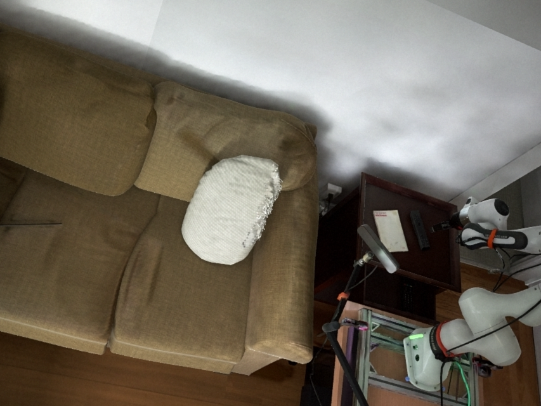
Of the pair the pillow seen at 232,233 and the white booklet seen at 389,227, the one farther out is the white booklet.
Of the pair point 488,45 and the dark grey remote control seen at 414,215, the one farther out is the dark grey remote control seen at 414,215.
Of the pair point 65,258 and point 247,256, the one farther out is point 247,256.
Of the pair point 474,325 and point 413,117, the one farther out is point 413,117.
